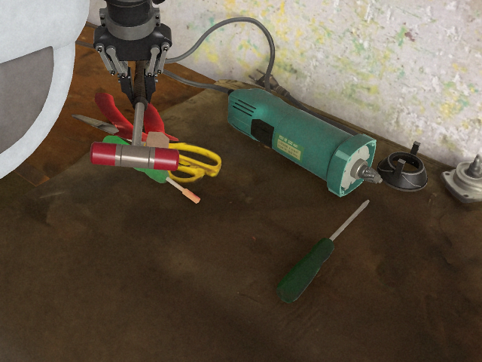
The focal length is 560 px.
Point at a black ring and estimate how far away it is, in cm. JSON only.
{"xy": [400, 182], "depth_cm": 72.9}
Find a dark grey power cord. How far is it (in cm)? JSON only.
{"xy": [272, 58], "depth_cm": 86.3}
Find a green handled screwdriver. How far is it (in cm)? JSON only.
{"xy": [306, 271], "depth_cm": 58.0}
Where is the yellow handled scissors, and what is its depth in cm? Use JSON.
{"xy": [197, 169], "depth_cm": 71.6}
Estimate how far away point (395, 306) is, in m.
0.585
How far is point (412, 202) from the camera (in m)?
0.718
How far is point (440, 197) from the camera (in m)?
0.732
